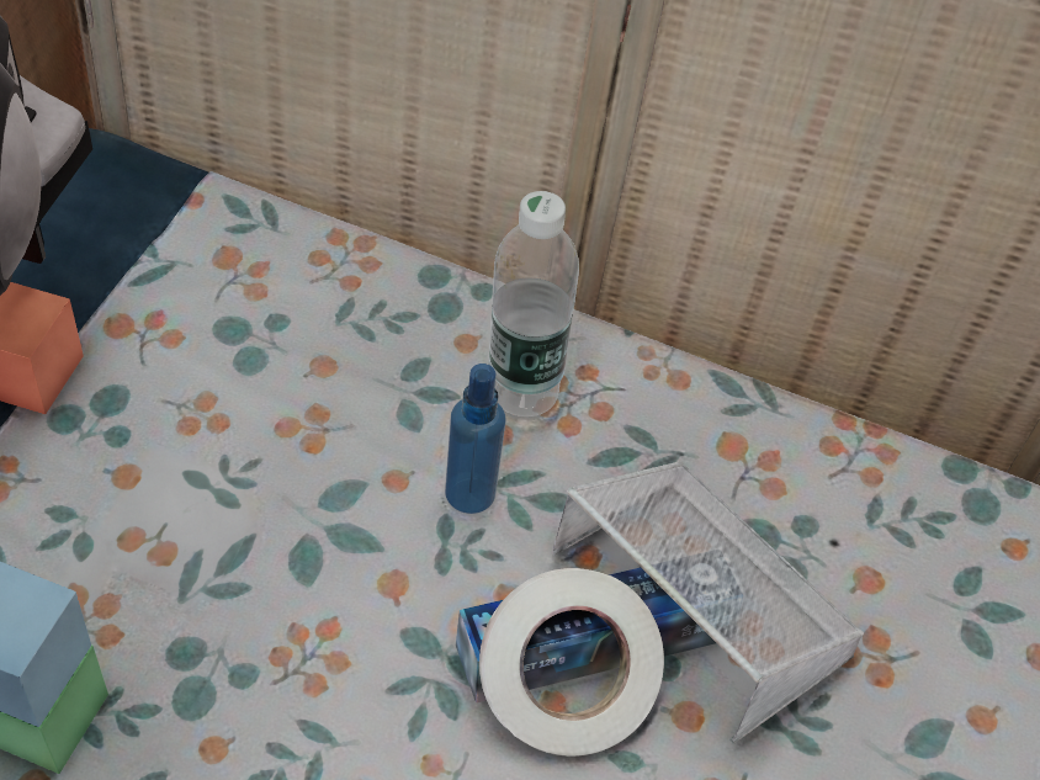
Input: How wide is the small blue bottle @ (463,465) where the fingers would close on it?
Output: ~41 millimeters
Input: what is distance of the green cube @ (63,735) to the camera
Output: ~986 millimeters
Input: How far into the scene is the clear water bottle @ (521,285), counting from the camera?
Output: ~1059 millimeters
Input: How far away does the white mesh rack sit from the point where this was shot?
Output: ~989 millimeters
